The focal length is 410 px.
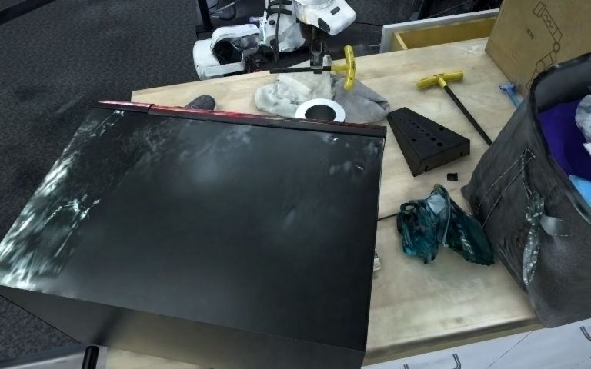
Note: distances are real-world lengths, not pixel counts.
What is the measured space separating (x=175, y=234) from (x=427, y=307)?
0.470 metres

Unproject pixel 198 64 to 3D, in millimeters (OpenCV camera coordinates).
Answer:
(-303, -378, 1284)

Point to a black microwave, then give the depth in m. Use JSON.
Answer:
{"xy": [205, 239], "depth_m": 0.515}

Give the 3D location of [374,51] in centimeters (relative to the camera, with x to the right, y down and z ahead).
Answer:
(51.6, -87.4, 267.7)

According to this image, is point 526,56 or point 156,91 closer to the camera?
point 526,56

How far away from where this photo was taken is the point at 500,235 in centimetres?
72.3

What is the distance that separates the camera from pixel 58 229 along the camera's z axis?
21.09 inches

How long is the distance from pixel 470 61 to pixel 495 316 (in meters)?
0.745

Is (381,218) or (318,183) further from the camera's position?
(381,218)

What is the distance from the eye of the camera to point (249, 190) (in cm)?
55.6

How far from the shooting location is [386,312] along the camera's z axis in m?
0.730

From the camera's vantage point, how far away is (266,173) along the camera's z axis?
0.572 meters

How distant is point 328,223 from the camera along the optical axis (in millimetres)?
518

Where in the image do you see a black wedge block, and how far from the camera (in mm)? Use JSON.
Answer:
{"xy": [425, 147], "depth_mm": 909}

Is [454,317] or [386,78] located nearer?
[454,317]

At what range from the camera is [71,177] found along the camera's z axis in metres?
0.586

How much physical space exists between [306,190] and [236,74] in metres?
0.919

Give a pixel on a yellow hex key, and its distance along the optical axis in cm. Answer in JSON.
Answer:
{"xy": [434, 79], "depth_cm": 109.2}

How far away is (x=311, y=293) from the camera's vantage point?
466 mm

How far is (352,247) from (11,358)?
65.48 inches

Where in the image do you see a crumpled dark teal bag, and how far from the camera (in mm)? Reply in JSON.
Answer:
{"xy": [428, 233], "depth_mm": 789}
